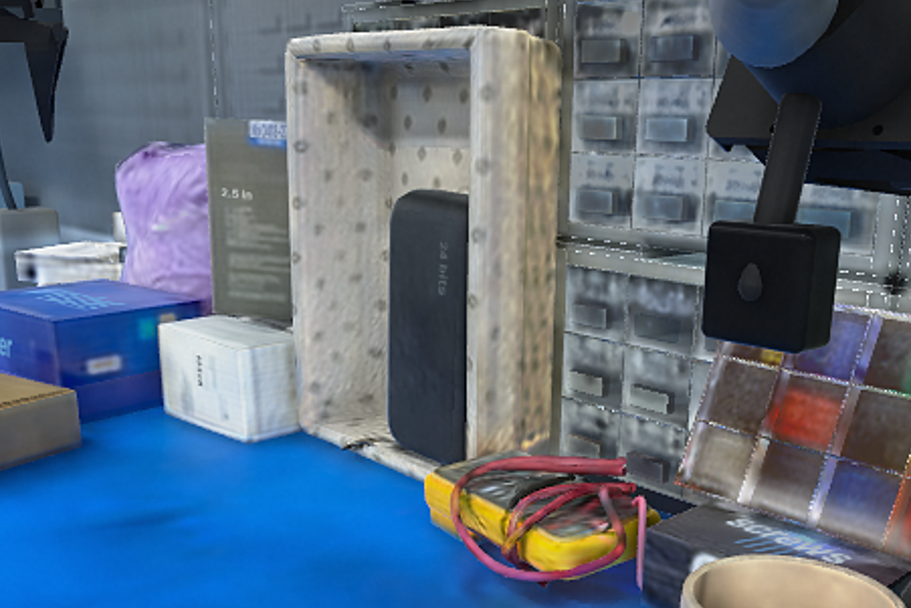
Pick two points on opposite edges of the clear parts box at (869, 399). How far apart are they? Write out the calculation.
Physical span ≈ 13.3 cm
Endpoints: (826, 534), (897, 313)
Span in the image = √((897 - 826)² + (534 - 313)²) = 232 px
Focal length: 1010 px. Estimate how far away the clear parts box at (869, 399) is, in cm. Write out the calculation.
Distance from the camera = focal length · physical span / span in the image = 1010 · 13.3 / 232 = 57.9 cm
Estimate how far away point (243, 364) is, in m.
0.889
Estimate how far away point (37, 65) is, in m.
0.686
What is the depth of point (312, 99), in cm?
85.6
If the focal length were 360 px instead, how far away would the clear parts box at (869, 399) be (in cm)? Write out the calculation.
Distance from the camera = focal length · physical span / span in the image = 360 · 13.3 / 232 = 20.6 cm
